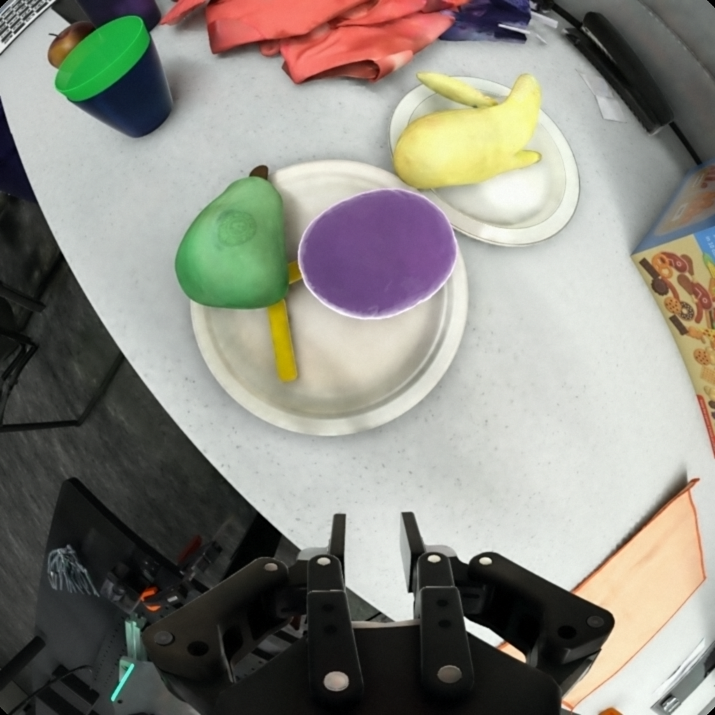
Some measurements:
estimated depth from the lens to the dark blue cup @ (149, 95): 17.3 cm
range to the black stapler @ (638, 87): 20.6 cm
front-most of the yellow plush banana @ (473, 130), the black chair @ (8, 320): The yellow plush banana
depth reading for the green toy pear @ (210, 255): 14.9 cm
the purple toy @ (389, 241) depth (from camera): 15.9 cm
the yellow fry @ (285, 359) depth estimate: 20.9 cm
